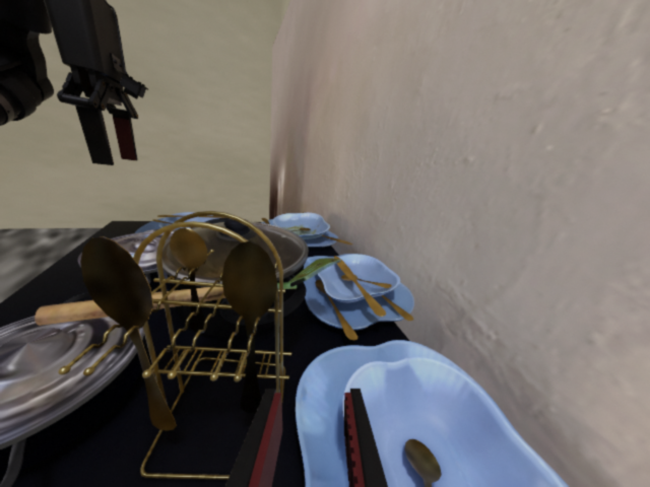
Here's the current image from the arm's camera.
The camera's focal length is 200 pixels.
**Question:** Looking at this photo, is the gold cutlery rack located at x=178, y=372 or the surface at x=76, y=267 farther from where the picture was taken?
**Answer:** The surface at x=76, y=267, I'd say.

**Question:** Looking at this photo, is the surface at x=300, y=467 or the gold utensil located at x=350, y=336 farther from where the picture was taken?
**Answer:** The gold utensil located at x=350, y=336, I'd say.

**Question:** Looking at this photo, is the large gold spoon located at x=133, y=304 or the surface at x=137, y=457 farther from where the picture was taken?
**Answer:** The surface at x=137, y=457, I'd say.

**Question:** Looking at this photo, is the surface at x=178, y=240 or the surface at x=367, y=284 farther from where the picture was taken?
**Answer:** The surface at x=367, y=284, I'd say.

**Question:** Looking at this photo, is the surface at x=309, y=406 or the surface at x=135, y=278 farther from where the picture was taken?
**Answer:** The surface at x=309, y=406, I'd say.

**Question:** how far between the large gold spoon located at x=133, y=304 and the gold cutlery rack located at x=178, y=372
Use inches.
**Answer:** It comes to 3.9 inches.

